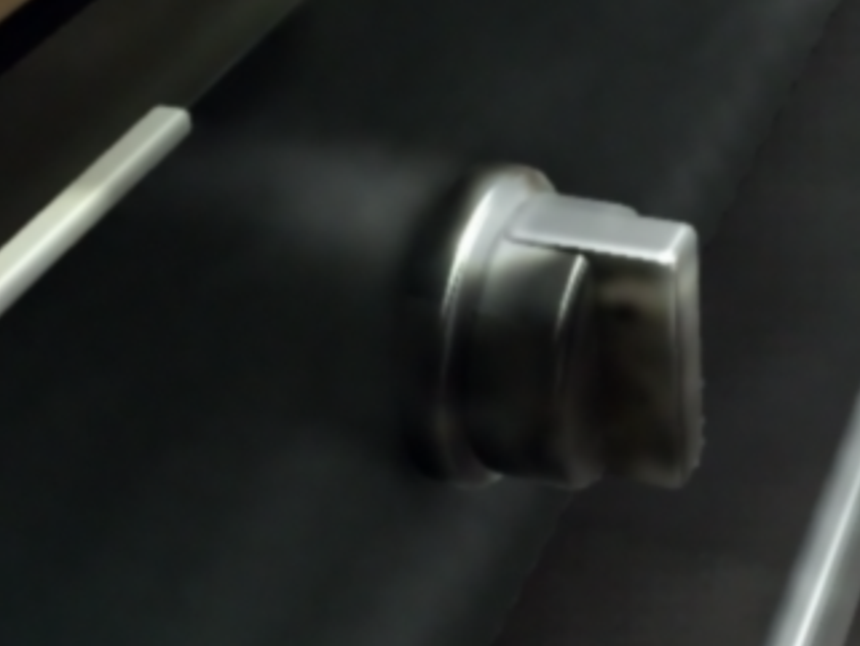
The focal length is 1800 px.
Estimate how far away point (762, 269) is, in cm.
42.4
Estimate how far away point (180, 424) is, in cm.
17.7
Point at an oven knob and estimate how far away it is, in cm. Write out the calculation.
Pixel: (547, 344)
Edge pixels: (402, 325), (698, 325)
Apparent size = 698 - 402 = 296 px
Real size: about 3.8 cm
Distance = focal length * real size / apparent size = 1800 * 3.8 / 296 = 23.1 cm
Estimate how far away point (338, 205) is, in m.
0.20
